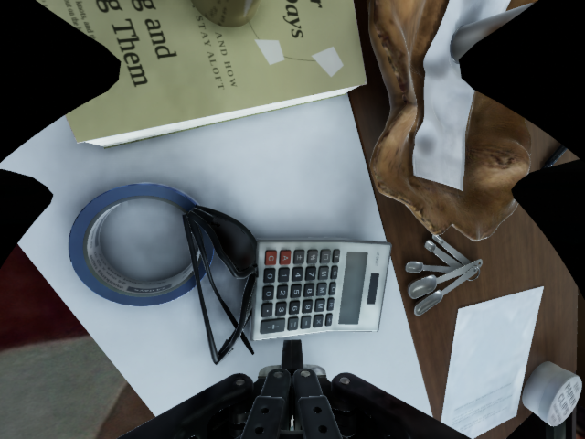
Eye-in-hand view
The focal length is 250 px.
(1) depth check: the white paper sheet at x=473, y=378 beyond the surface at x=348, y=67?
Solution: Yes.
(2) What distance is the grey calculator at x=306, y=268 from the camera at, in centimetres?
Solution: ~24.8 centimetres.
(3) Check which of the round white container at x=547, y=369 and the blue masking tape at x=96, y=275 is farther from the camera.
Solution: The round white container.
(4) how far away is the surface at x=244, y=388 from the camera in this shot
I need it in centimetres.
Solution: ~11.2 centimetres.
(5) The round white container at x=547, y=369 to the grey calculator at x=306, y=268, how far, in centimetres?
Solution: ~58.1 centimetres.
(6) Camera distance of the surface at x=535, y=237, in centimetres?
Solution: ~40.6 centimetres.
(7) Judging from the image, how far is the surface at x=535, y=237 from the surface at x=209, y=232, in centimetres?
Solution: ~50.7 centimetres.
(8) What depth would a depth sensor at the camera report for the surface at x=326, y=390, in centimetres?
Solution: ~11.8 centimetres.
